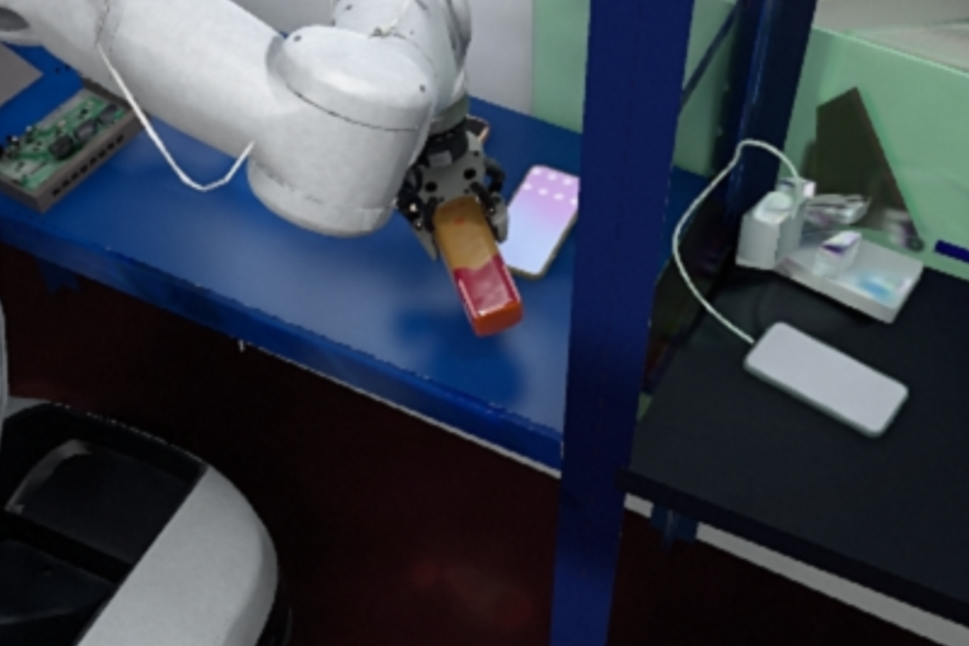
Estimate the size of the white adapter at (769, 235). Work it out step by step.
Physical span ≈ 8.1 cm
Edges: (763, 269), (778, 192)
Apparent span = √((778 - 763)² + (269 - 192)²) = 78 px
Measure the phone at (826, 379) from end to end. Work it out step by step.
Physical span ≈ 16.0 cm
Edges: (755, 342), (895, 415)
Apparent span = √((895 - 755)² + (415 - 342)²) = 158 px
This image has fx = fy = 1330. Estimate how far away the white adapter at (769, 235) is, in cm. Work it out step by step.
Distance = focal length × physical span / apparent span = 1330 × 8.1 / 78 = 138.1 cm
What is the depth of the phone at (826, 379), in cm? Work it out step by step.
Distance = focal length × physical span / apparent span = 1330 × 16.0 / 158 = 134.7 cm
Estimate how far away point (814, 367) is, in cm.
136.0
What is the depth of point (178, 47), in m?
0.841
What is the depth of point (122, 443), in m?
1.874
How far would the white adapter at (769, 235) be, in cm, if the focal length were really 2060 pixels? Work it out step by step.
Distance = focal length × physical span / apparent span = 2060 × 8.1 / 78 = 213.9 cm
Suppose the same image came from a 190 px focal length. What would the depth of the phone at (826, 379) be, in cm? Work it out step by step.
Distance = focal length × physical span / apparent span = 190 × 16.0 / 158 = 19.2 cm
